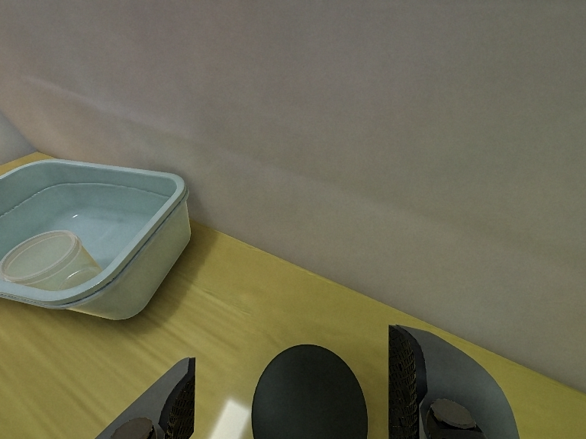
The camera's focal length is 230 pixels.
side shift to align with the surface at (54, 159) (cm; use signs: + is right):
-29.5
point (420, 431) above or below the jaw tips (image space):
below
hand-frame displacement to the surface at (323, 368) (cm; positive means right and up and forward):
(1.9, -2.2, 3.1)
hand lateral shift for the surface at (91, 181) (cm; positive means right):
-25.4
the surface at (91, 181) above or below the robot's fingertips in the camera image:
above
